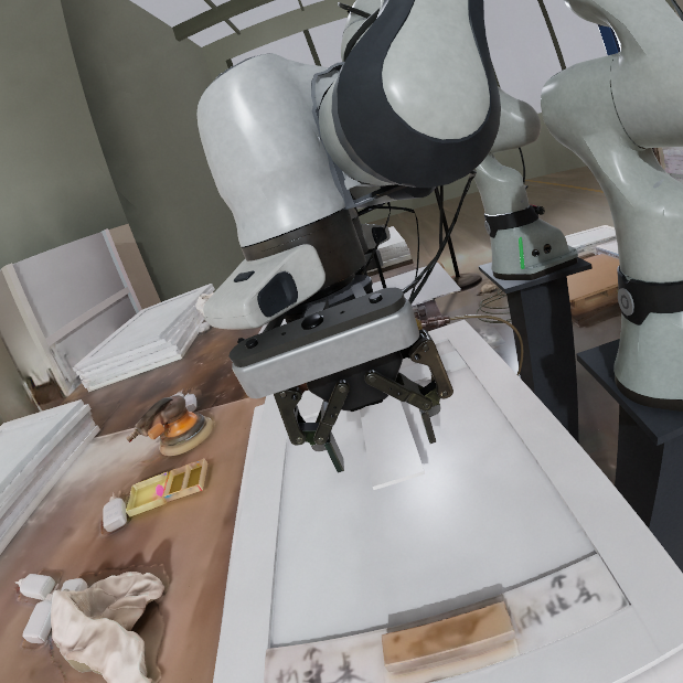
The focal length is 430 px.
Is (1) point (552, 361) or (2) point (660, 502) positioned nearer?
(2) point (660, 502)

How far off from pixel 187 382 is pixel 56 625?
75.9 cm

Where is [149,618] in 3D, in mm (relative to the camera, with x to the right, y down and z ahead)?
(-222, 319, 386)

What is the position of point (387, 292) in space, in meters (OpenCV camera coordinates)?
(0.029, -0.030, 0.265)

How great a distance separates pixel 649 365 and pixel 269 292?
0.43 meters

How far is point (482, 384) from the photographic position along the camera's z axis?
1.854 feet

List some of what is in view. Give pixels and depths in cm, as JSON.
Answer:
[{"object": "board", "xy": [490, 627], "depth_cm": 24.5}, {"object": "dirty rag", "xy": [107, 641], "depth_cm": 31.7}]

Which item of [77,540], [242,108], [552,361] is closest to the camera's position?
[242,108]

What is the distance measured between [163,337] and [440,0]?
126.8cm

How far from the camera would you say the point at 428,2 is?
7.23 inches

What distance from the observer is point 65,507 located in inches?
25.92

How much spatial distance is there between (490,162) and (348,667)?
964 mm

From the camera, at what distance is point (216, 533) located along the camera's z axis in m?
0.50

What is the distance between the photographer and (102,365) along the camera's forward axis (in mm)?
1281

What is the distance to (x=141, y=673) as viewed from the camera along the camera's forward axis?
0.983 feet

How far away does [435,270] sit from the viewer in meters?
1.18

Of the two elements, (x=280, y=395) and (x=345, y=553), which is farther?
(x=345, y=553)

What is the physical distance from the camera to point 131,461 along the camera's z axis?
75.2 cm
